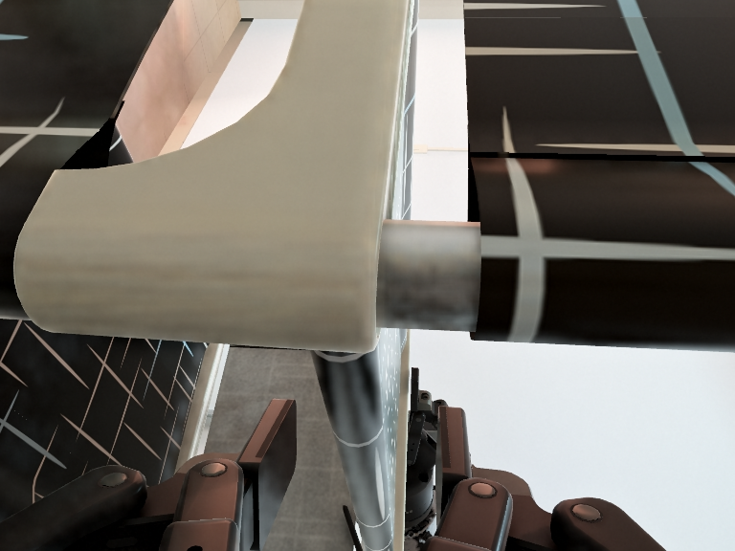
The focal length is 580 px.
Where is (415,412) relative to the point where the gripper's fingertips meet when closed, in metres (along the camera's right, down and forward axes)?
(0.045, 0.082, 0.371)

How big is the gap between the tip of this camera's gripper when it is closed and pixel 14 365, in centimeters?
20.9

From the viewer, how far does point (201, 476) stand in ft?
0.382

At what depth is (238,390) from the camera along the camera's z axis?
53.6 centimetres

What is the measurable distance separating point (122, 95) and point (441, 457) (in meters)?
0.097

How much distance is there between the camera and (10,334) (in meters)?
0.279

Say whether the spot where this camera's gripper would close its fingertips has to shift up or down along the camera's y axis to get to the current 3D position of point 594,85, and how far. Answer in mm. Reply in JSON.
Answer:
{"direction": "up", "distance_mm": 70}

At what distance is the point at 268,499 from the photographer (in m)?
0.136

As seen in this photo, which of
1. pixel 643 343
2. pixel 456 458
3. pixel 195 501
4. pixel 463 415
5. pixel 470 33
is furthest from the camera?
pixel 463 415

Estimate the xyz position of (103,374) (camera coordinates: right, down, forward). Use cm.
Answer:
(-16.7, 6.3, 36.6)

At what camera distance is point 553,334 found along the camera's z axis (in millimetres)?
53

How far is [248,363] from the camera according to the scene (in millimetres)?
552

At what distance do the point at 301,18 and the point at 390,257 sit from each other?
38 mm

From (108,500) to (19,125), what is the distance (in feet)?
0.234

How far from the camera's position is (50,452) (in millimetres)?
313

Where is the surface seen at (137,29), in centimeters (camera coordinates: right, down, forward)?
(-3.4, -3.6, 8.4)

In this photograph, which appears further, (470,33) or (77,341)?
(77,341)

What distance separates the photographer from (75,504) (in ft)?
0.349

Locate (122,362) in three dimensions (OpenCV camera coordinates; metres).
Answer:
(-0.165, 0.058, 0.390)

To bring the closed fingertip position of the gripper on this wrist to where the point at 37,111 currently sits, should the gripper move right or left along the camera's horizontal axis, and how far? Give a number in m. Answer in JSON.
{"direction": "left", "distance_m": 0.042}

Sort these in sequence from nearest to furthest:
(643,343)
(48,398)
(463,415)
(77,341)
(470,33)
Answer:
1. (643,343)
2. (470,33)
3. (463,415)
4. (48,398)
5. (77,341)

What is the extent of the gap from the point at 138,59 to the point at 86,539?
90 mm

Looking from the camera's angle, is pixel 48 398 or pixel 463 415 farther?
pixel 48 398

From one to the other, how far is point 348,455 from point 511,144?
0.326 feet

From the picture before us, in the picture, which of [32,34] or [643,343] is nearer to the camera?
[643,343]

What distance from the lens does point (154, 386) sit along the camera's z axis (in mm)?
439

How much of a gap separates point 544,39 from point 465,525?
3.20 inches
